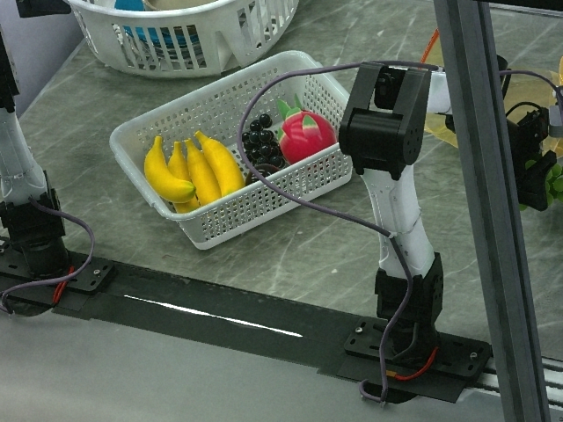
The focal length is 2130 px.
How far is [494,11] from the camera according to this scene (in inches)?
138.96

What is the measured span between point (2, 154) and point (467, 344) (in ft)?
2.358

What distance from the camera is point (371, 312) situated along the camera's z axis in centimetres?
305.0

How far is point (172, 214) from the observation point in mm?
3121

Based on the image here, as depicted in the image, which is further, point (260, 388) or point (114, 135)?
point (114, 135)

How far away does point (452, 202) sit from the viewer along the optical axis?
3.195 metres

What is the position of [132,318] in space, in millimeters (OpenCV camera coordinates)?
(-219, 158, 3122)

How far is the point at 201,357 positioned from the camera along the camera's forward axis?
3.035 m

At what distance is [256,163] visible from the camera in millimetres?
3303

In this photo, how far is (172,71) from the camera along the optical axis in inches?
138.56

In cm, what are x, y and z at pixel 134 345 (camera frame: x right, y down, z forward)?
(-21.3, 19.4, 308.0)

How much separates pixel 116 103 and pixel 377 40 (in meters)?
0.445

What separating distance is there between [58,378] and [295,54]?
670mm

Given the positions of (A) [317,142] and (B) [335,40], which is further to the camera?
(B) [335,40]

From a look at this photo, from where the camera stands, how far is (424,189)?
3.229 metres

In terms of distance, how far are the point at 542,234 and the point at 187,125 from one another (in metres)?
0.601

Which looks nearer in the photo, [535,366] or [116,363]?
[535,366]
